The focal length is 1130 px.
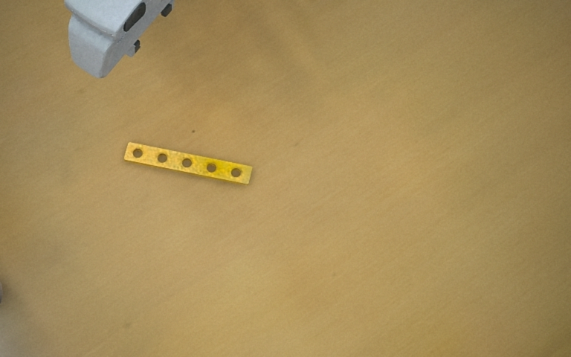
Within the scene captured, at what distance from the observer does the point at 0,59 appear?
1384 mm

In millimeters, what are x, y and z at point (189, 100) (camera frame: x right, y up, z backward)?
(-118, 96, -1388)

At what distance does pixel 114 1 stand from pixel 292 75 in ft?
1.308

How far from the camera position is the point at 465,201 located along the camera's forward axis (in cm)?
137.1

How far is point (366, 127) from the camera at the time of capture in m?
1.397

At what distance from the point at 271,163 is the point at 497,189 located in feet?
0.918

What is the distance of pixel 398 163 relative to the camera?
54.42 inches

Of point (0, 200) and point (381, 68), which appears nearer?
point (0, 200)

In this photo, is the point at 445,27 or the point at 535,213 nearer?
the point at 535,213

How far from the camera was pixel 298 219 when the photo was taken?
1341 mm

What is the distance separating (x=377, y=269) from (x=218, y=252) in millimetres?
187

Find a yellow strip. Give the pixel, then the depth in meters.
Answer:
(200,170), 1.347 meters

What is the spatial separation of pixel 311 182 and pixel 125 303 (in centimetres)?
26.6

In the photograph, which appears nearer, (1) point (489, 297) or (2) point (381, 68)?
(1) point (489, 297)

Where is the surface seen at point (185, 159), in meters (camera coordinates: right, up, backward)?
(-0.120, 0.023, -1.353)

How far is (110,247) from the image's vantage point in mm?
1305

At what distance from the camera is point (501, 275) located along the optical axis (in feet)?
4.392

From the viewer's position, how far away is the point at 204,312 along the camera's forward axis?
128.6 centimetres
